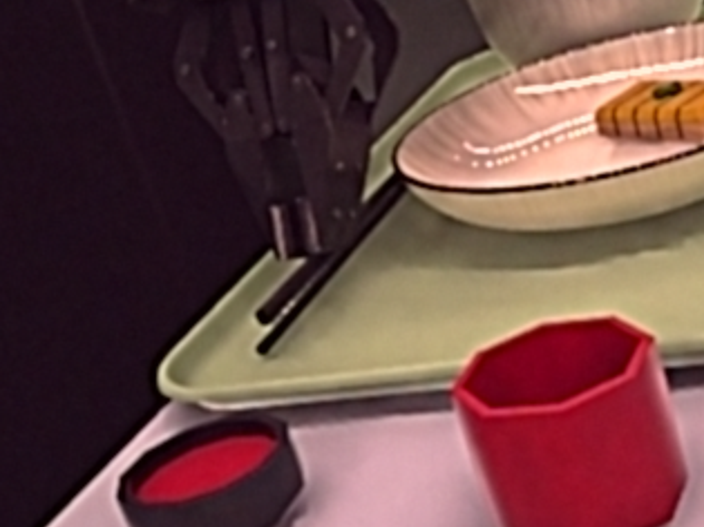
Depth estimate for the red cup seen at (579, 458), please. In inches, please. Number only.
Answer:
12.5
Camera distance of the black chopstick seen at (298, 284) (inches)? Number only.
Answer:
19.5
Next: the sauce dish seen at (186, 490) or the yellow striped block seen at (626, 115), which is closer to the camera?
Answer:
sauce dish
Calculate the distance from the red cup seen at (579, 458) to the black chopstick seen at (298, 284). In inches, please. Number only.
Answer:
7.7
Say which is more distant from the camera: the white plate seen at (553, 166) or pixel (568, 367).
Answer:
white plate seen at (553, 166)
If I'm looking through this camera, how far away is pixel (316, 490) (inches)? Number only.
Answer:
15.9
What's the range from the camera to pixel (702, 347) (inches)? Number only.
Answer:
15.0
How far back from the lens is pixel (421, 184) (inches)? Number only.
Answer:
20.3
